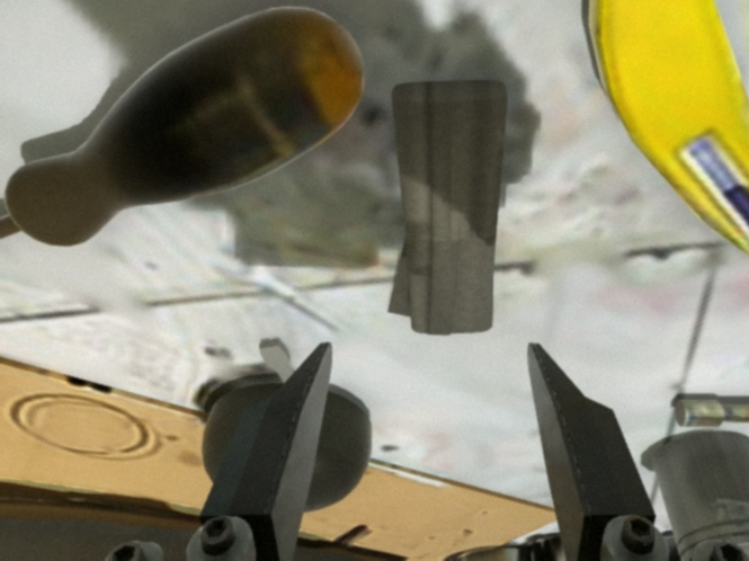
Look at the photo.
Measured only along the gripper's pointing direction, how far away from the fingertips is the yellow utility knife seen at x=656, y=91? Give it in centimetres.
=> About 1.7 cm
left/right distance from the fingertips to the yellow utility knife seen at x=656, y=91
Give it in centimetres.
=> Right by 5.7 cm
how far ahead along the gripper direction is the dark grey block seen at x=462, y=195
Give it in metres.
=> About 0.030 m
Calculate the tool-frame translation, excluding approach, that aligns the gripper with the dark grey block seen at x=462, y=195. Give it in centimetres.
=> Right by 1.0 cm, up by 3.3 cm
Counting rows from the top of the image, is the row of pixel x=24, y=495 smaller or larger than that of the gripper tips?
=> Larger
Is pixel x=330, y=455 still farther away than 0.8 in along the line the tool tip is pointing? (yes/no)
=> Yes
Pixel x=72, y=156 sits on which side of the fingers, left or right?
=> Left
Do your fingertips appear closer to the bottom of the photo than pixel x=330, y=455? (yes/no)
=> No
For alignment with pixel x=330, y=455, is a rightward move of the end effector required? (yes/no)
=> No
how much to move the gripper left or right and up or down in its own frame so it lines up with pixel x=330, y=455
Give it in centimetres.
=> Left by 4.3 cm, down by 9.5 cm
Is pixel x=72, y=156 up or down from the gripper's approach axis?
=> Up
